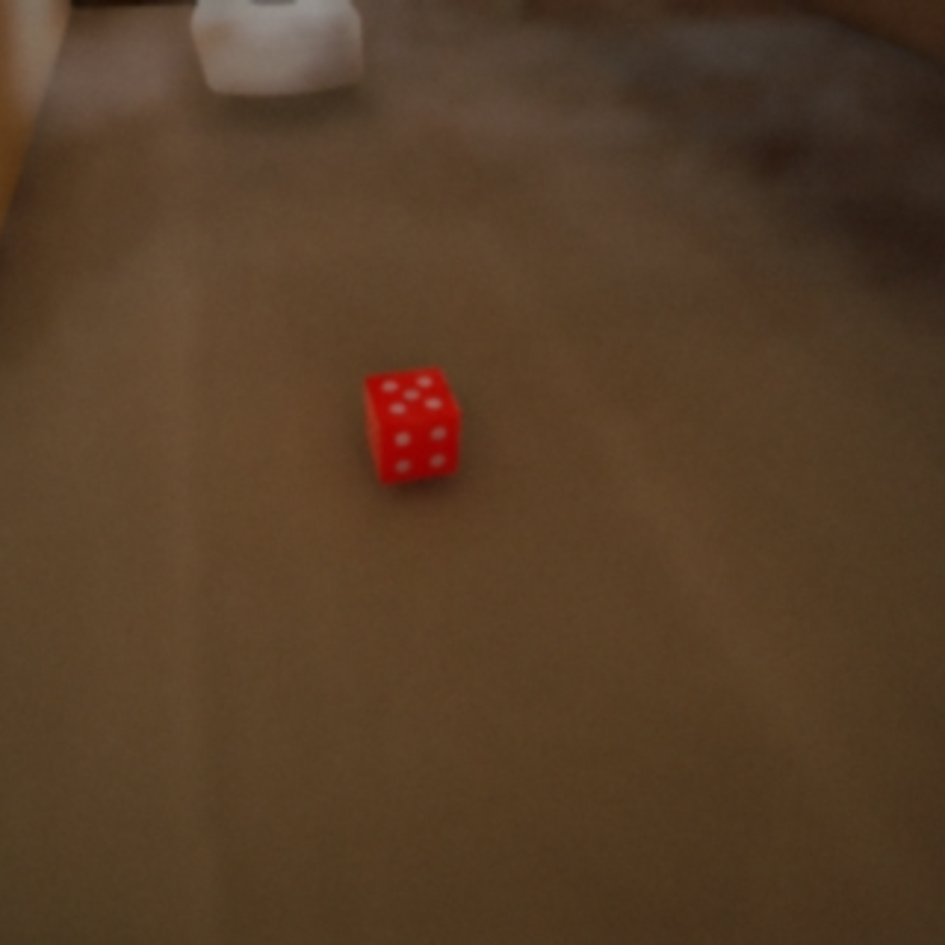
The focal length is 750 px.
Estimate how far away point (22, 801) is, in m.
0.103
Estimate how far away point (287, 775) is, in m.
0.106
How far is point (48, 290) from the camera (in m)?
0.199
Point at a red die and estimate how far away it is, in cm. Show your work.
Location: (394, 406)
Edge pixels: (406, 372), (420, 477)
Apparent span = sqrt((420 - 406)^2 + (477 - 372)^2) = 106 px
Physical span ≈ 2.1 cm
Depth = focal length * physical span / apparent span = 750 * 2.1 / 106 = 14.9 cm
